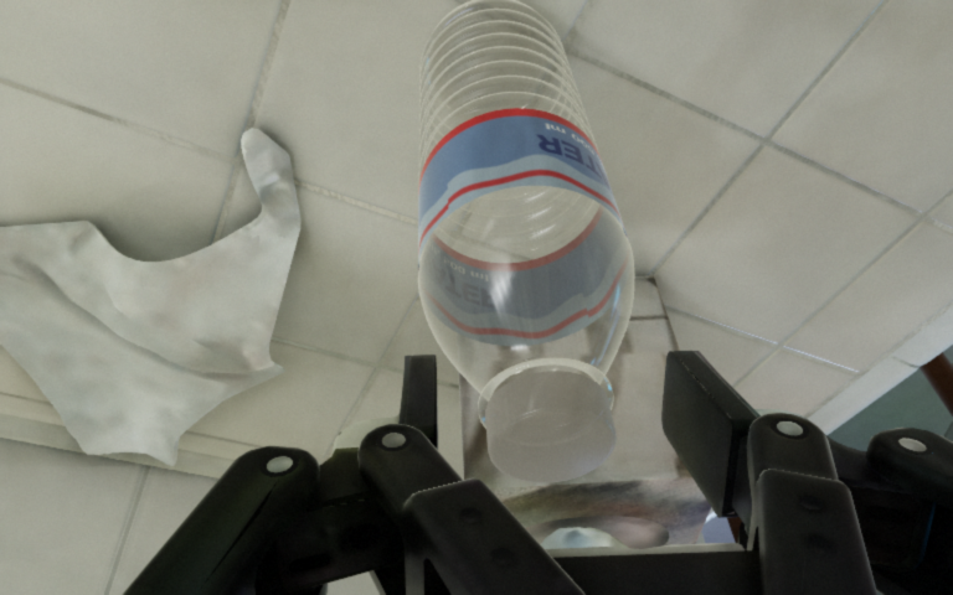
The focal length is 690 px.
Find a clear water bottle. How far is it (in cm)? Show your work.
Position in the image: (494, 133)
Edge pixels: (418, 214), (620, 214)
Span in the image = 620 - 418 = 202 px
Actual span ≈ 5.6 cm
Depth = focal length * actual span / span in the image = 690 * 5.6 / 202 = 19.1 cm
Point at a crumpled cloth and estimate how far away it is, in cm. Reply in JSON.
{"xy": [123, 384], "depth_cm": 40.6}
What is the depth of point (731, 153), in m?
0.34
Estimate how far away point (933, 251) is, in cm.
38.8
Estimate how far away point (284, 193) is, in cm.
33.4
